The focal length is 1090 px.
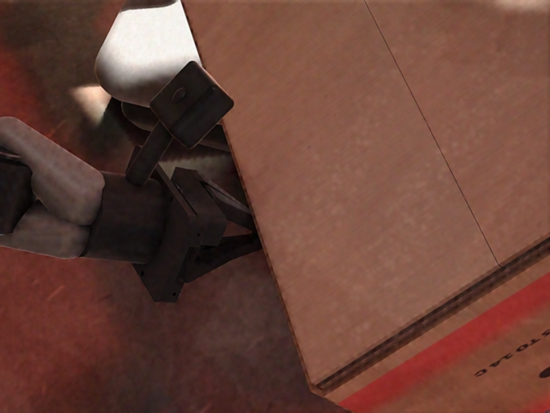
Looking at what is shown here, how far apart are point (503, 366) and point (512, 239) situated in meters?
0.113

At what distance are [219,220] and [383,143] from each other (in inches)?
4.58

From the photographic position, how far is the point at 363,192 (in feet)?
2.262

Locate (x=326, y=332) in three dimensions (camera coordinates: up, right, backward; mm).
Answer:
(-77, 31, -661)

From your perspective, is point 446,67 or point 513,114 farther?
point 446,67

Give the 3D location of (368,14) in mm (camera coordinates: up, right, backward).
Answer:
(133, 65, -753)

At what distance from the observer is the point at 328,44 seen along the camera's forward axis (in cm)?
76.4

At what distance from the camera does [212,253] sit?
74.8 centimetres

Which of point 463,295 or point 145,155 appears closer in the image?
point 463,295

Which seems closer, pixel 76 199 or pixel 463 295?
pixel 463 295

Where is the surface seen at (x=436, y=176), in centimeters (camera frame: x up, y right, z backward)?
(1.8, 9.8, -66.0)

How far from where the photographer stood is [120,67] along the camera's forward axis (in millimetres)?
1356

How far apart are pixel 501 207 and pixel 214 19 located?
32.5 centimetres

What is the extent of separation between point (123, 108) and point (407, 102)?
81.6 centimetres

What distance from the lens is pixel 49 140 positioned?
67.5 cm

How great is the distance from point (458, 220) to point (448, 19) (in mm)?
148

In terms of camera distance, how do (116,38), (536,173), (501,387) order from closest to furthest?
1. (536,173)
2. (501,387)
3. (116,38)

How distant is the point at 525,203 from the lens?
0.615 metres

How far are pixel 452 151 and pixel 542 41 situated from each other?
0.085m

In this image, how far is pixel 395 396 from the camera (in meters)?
0.678

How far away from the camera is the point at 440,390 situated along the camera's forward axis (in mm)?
689

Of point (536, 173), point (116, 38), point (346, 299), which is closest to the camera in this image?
point (536, 173)

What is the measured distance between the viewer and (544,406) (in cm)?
74.6
